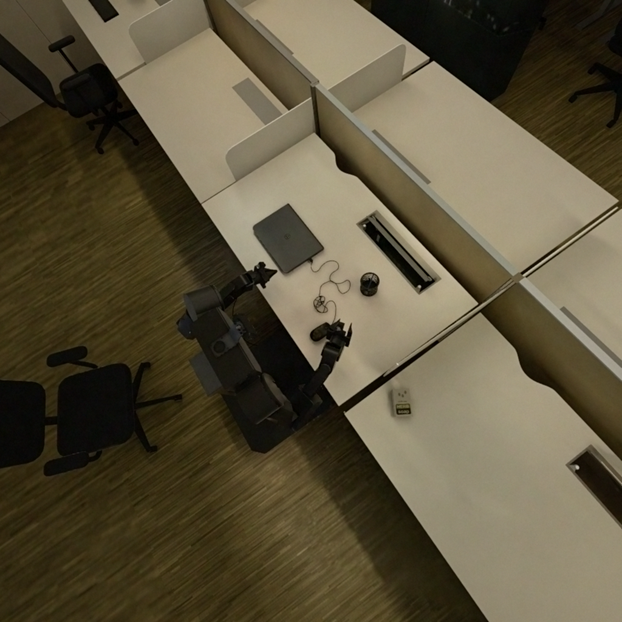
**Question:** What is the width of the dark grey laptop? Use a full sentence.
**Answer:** The dark grey laptop is approximately 0.25 metres in width.

